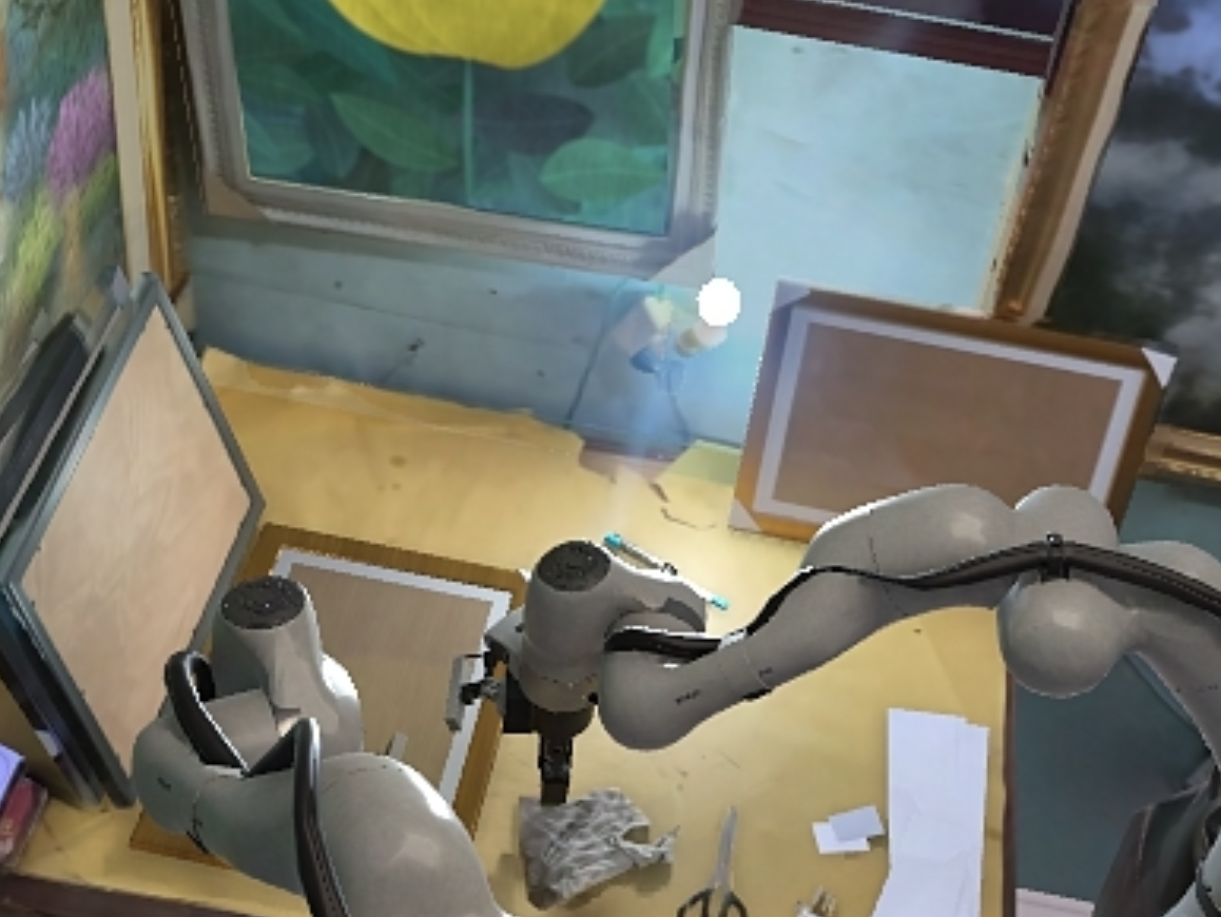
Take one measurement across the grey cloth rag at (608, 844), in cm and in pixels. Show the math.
True size ≈ 17.2 cm
Edge pixels: (518, 854), (676, 837)
Size in pixels = √((676 - 518)² + (854 - 837)²) = 159 px
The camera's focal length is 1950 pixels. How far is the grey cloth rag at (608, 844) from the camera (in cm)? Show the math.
Distance from the camera = focal length × true size / size in pixels = 1950 × 17.2 / 159 = 210.9 cm
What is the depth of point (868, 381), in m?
2.332
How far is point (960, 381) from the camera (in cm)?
231.4
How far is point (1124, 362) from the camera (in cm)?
226.5
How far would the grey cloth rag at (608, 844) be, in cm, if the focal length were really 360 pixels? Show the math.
Distance from the camera = focal length × true size / size in pixels = 360 × 17.2 / 159 = 38.9 cm
